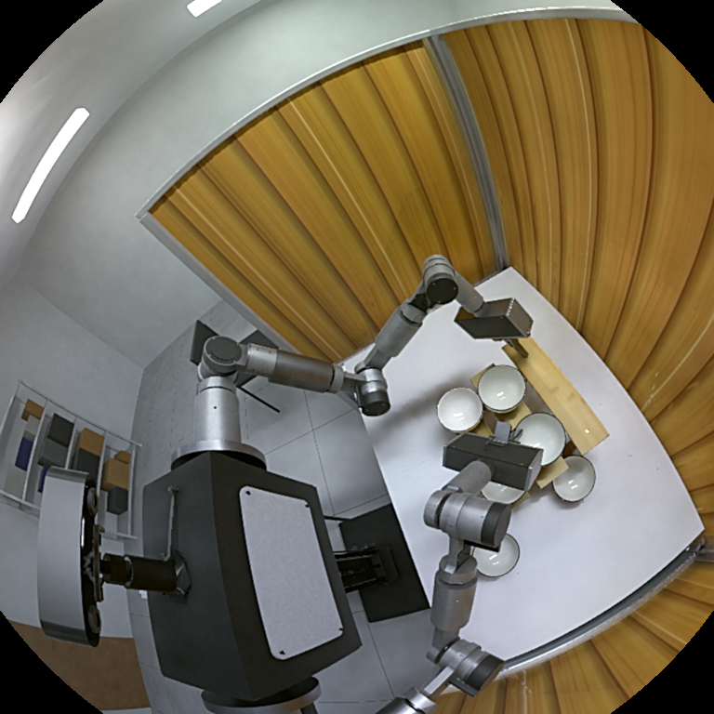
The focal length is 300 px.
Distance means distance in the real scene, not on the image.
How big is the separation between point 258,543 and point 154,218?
773mm

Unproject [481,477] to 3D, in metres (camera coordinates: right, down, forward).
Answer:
(0.177, 0.172, 0.383)

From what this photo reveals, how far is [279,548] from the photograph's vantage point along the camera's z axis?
31.0cm

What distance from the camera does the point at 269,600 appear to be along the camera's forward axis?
241mm

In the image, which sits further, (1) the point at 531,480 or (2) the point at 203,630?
(1) the point at 531,480

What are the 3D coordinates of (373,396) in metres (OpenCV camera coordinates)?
(0.033, 0.079, 0.602)

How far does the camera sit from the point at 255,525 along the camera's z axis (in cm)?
30.1

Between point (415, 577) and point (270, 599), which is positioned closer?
point (270, 599)

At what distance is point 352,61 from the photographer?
0.459 metres

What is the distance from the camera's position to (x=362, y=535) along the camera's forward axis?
1.162 meters

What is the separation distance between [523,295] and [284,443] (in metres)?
1.768

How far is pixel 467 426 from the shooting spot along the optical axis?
0.707m

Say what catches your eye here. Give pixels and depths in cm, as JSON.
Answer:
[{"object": "white bowl", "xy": [465, 402], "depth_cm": 74.1}]

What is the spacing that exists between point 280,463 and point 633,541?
198.5 centimetres

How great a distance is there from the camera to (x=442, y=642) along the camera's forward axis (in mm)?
290

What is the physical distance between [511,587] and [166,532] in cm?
74.2

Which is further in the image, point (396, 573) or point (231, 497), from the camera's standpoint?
point (396, 573)

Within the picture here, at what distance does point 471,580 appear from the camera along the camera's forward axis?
299 mm
